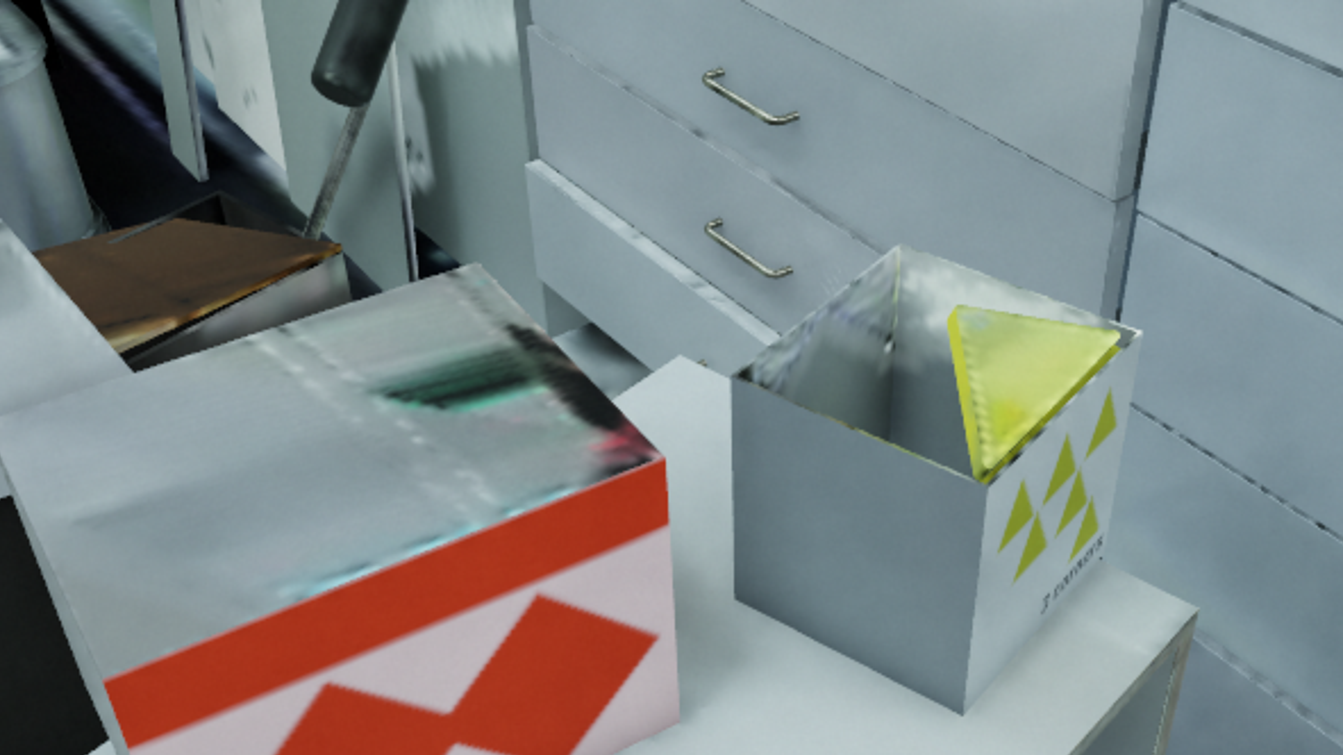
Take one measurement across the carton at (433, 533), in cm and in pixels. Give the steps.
Real span ≈ 19.3 cm
Edge pixels: (86, 688), (647, 439)
Apparent span = √((647 - 86)² + (688 - 439)²) = 614 px
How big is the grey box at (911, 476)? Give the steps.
Real span ≈ 16.6 cm
Edge pixels: (846, 656), (986, 275)
Apparent span = √((986 - 846)² + (656 - 275)²) = 406 px
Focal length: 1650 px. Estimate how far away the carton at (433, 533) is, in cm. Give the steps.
Depth = focal length × real span / apparent span = 1650 × 19.3 / 614 = 51.9 cm
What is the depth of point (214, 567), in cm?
51.5
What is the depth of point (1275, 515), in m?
1.07
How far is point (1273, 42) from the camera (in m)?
0.93
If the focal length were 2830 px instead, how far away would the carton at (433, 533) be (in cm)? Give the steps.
Depth = focal length × real span / apparent span = 2830 × 19.3 / 614 = 89.0 cm
